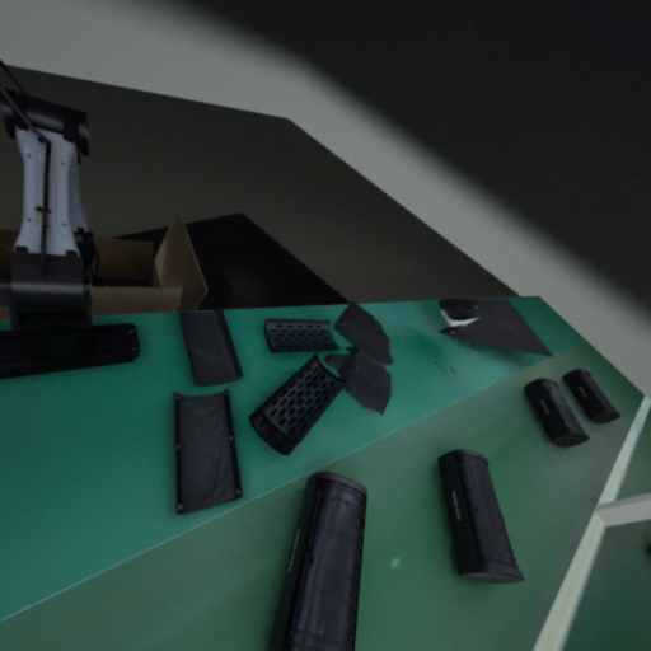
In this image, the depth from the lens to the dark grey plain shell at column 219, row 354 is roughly 591 mm.
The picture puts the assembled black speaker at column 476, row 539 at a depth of 510 mm.
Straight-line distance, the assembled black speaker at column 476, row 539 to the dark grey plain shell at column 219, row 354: 583 mm.
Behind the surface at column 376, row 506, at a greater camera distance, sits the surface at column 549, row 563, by 93 mm.
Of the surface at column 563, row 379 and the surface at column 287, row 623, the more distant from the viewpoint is the surface at column 563, row 379.
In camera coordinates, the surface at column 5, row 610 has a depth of 295 mm.
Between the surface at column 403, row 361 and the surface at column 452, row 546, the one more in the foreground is the surface at column 452, row 546.
